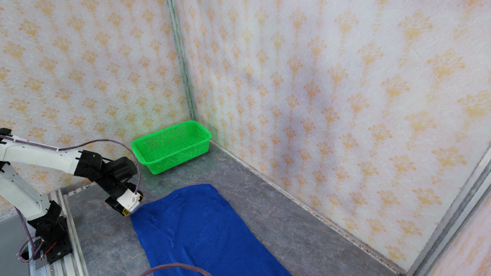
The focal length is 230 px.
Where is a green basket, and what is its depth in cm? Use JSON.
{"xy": [196, 135], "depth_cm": 133.8}
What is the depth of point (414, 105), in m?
0.508
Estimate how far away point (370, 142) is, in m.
0.622
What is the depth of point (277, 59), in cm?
74.9
